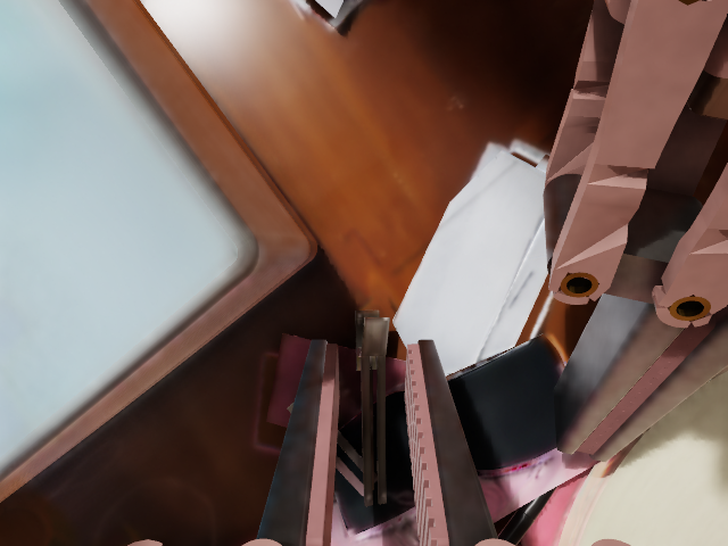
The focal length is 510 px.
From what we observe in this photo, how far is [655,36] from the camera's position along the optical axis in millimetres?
58

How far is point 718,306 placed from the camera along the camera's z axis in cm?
8.3

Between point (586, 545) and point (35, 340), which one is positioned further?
point (586, 545)

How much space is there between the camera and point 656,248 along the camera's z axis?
8.7 cm

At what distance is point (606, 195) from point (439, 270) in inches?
3.69

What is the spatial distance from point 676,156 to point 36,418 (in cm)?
12.2

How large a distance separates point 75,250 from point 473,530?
8.2 centimetres

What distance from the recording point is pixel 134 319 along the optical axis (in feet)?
0.270

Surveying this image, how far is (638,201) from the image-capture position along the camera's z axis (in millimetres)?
73

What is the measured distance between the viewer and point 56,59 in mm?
80

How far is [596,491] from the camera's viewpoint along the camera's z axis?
0.519 feet

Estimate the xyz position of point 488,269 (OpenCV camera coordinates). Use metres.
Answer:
(0.041, -0.001, 0.166)

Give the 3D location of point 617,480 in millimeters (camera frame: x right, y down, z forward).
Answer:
(78, 64, 157)

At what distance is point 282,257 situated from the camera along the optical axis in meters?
0.109

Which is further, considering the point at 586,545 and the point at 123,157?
the point at 586,545

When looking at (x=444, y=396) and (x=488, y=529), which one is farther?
(x=444, y=396)
